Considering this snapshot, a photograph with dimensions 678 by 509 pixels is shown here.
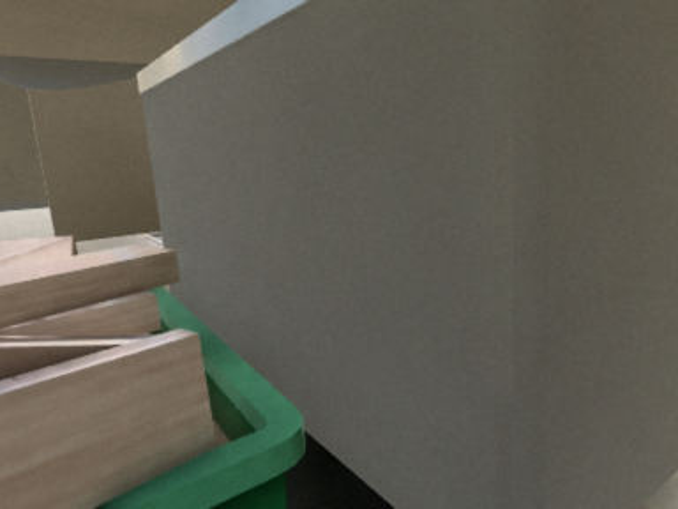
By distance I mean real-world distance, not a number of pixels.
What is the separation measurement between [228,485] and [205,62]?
0.933 ft

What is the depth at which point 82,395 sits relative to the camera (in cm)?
18.0

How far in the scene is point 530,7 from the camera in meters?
0.14

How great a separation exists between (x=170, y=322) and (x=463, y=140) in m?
0.31

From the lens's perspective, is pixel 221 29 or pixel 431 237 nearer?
pixel 431 237

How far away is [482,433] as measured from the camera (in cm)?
18.3

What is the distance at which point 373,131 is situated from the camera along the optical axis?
0.21 metres

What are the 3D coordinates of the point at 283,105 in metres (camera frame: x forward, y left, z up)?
(0.274, 0.030, 0.082)

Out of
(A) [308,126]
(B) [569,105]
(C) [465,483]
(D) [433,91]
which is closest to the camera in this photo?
(B) [569,105]

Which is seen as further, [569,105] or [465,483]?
[465,483]

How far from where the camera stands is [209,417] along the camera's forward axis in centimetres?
21.3

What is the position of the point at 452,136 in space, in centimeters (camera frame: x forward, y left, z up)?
(17.1, -4.0, 4.1)

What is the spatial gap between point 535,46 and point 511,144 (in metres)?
0.03

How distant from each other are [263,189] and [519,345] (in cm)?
19.7

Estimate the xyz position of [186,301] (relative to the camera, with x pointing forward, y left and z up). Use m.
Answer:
(0.524, 0.156, -0.048)

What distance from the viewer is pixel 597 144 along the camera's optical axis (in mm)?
167

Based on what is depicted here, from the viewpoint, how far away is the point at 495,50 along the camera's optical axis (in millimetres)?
150

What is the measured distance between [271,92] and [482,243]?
17.0cm

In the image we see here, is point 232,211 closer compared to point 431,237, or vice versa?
point 431,237

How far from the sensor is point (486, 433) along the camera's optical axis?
181mm

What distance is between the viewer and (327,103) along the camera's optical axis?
0.774ft

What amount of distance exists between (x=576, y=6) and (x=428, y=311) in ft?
0.39

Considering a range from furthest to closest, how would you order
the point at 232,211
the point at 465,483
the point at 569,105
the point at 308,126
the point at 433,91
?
1. the point at 232,211
2. the point at 308,126
3. the point at 465,483
4. the point at 433,91
5. the point at 569,105
